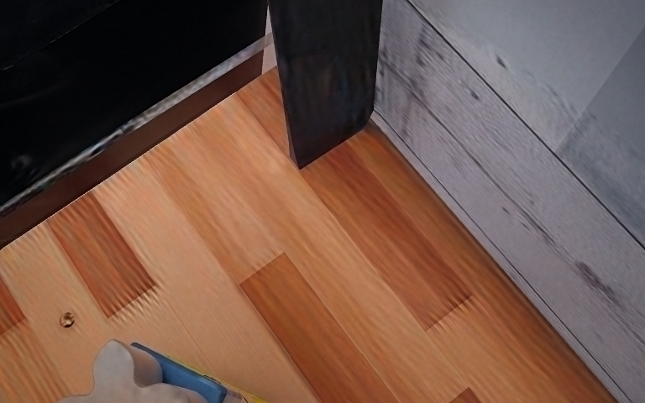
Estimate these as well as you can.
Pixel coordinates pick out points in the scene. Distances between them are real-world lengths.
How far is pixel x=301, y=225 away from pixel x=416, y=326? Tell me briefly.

It's about 3.0 inches.

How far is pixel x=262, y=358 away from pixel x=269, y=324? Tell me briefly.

It's about 0.7 inches.

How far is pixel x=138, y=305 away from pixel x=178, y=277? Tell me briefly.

It's about 0.9 inches.

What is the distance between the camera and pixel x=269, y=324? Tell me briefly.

It's 13.1 inches away.

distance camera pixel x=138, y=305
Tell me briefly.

That's 13.3 inches.

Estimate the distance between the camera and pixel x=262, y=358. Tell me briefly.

I'd say 12.9 inches.

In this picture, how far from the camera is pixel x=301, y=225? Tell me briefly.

Close to 13.7 inches.

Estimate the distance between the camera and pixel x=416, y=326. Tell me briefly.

13.0 inches or so.

